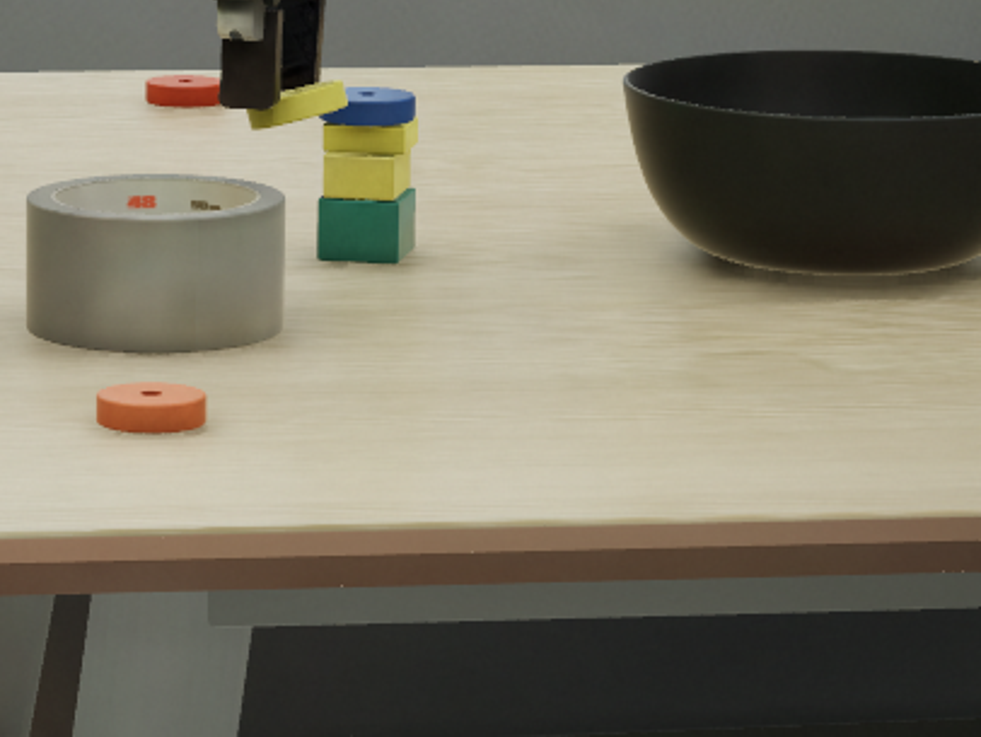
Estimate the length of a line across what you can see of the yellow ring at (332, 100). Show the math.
True span ≈ 3.6 cm
Opposite edges: (249, 116), (345, 92)
Span in the image = √((345 - 249)² + (116 - 92)²) = 99 px
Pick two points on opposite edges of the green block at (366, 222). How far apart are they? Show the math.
True span ≈ 2.4 cm
Opposite edges: (366, 200), (366, 262)
Span in the image = 262 - 200 = 62 px
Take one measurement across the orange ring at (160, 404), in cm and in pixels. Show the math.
True span ≈ 3.6 cm
Opposite edges: (96, 407), (207, 407)
Span in the image = 207 - 96 = 111 px
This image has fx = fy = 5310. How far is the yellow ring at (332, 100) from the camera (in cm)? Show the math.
Distance = focal length × true span / span in the image = 5310 × 3.6 / 99 = 193.1 cm
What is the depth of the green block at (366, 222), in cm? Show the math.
Distance = focal length × true span / span in the image = 5310 × 2.4 / 62 = 205.5 cm
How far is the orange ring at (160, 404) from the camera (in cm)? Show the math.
Distance = focal length × true span / span in the image = 5310 × 3.6 / 111 = 172.2 cm
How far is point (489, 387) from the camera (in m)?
1.816
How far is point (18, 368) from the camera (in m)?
1.841
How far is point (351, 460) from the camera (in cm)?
170.5
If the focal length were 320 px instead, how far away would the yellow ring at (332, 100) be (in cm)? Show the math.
Distance = focal length × true span / span in the image = 320 × 3.6 / 99 = 11.6 cm
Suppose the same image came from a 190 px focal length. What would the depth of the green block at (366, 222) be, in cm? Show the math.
Distance = focal length × true span / span in the image = 190 × 2.4 / 62 = 7.4 cm
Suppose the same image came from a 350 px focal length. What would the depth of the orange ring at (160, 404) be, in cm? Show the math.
Distance = focal length × true span / span in the image = 350 × 3.6 / 111 = 11.4 cm
